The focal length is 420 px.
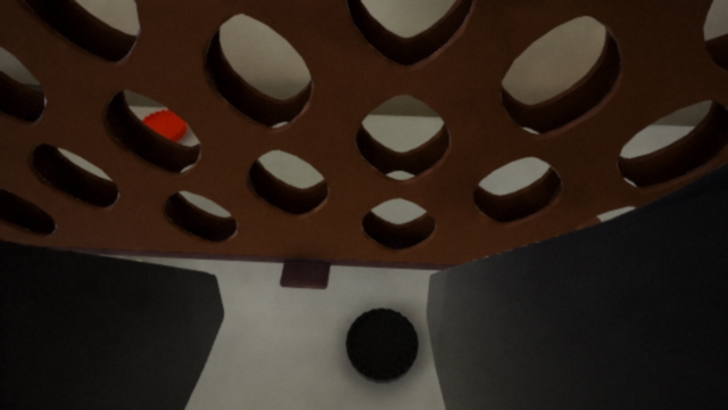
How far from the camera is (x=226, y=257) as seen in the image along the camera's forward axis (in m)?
0.16

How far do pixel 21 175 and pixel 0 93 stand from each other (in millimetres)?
25

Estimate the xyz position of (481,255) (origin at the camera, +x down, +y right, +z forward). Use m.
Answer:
(0.018, 0.042, 0.149)

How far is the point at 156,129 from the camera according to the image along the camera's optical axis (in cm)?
27.4

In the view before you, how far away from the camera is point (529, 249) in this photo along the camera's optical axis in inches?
1.51

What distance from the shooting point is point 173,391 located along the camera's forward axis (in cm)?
6.9

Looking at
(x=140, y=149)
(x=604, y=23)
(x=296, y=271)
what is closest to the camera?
(x=604, y=23)

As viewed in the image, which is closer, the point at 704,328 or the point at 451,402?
the point at 704,328

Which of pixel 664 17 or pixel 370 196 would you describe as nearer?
pixel 664 17

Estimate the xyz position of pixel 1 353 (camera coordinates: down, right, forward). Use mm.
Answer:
(13, -32, 38)

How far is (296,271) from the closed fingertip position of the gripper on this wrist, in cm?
6.9

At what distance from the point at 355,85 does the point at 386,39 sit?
14 millimetres

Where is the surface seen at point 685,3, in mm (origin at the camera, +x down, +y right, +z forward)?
(-37, 59, 77)

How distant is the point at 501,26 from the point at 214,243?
0.12 metres

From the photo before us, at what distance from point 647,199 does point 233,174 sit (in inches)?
4.71

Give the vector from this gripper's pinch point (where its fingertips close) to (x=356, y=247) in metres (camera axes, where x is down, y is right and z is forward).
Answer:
(-0.004, 0.006, 0.061)

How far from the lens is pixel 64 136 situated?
0.383 ft

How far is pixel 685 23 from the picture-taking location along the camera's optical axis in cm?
8.0

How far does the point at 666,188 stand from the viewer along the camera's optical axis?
0.12 meters

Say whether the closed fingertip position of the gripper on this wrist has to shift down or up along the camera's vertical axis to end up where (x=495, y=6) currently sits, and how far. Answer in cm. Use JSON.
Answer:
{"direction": "up", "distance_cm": 5.7}

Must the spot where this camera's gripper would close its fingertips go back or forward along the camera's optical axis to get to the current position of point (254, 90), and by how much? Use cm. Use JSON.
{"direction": "forward", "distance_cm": 2.4}

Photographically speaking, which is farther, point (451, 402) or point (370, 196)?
point (370, 196)

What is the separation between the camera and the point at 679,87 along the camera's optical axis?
0.299 feet

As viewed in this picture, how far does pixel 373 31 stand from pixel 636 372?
90 millimetres

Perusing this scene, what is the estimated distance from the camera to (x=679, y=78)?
89 mm

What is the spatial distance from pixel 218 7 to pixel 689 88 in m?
0.10

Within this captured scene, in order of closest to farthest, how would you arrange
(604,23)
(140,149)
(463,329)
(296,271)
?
(463,329) → (604,23) → (140,149) → (296,271)
